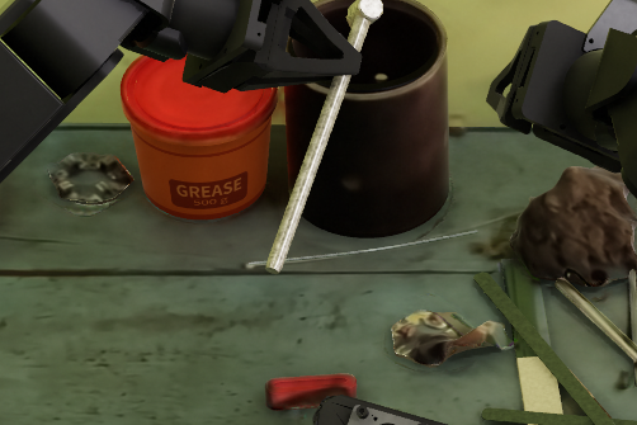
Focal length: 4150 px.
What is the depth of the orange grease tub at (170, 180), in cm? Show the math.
Actual size ≈ 9.6 cm
Edges: (140, 173), (267, 165)
Size in the image = √((267 - 140)² + (173 - 165)²) = 127 px
Distance = focal length · actual size / size in the image = 4150 · 9.6 / 127 = 313.7 cm
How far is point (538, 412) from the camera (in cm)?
293.5
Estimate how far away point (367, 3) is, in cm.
280.7
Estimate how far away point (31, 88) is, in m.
2.679
